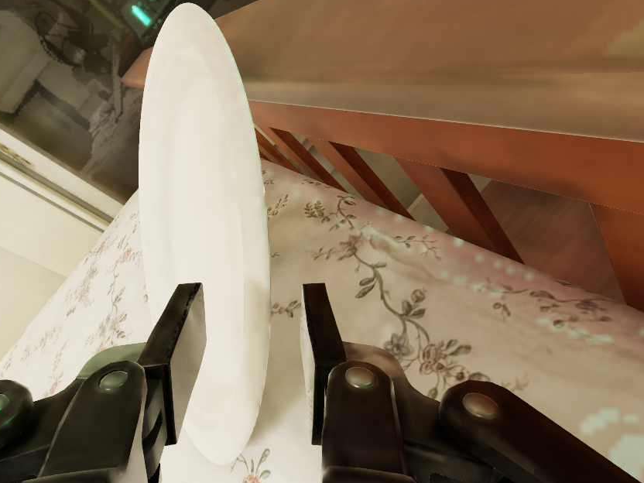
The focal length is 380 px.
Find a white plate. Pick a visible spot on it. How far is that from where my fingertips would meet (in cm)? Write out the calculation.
Where the fingertips would meet: pixel (251, 312), depth: about 11.4 cm
White plate: pixel (197, 230), depth: about 24.8 cm
Forward = object depth - fingertip depth = 24.8 - 11.4 = 13.4 cm
Right of the fingertips: about -4.3 cm
Down from the fingertips: about -2.4 cm
Distance = sqrt(forward^2 + right^2 + down^2) = sqrt(13.4^2 + (-4.3)^2 + (-2.4)^2) = 14.3 cm
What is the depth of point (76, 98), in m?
0.694
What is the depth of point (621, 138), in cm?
6.2
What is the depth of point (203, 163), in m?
0.227
